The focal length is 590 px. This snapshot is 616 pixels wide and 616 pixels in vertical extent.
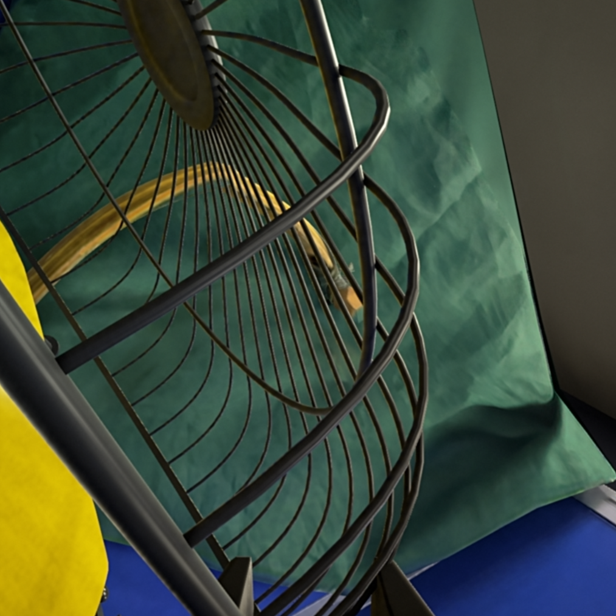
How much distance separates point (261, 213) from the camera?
0.383 m

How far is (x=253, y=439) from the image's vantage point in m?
0.439

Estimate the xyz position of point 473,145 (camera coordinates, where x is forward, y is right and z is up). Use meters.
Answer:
(0.484, 0.135, 0.132)

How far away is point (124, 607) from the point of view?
1.564ft

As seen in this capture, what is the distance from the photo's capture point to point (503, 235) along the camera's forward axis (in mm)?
516

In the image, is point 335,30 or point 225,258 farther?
point 335,30

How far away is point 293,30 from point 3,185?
0.723 feet

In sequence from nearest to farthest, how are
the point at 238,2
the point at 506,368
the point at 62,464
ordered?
the point at 62,464, the point at 238,2, the point at 506,368

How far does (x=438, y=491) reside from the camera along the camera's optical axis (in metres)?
0.471

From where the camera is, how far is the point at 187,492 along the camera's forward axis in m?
0.225

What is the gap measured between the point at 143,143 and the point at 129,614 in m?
0.368

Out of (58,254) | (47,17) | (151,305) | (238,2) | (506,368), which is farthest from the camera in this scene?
(506,368)

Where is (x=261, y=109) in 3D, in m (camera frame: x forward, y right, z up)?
(0.129, -0.010, 0.043)

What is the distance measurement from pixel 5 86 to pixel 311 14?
0.364m

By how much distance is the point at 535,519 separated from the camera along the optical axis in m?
0.561

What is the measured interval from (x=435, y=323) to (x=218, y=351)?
186 mm

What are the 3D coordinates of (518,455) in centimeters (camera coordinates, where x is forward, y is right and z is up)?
(50.3, 17.8, -12.5)

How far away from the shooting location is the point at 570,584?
0.488 m

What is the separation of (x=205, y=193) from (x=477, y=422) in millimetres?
359

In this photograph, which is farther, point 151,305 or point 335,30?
point 335,30

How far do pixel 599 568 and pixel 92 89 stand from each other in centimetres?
53.2

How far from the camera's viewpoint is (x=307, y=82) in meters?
0.425
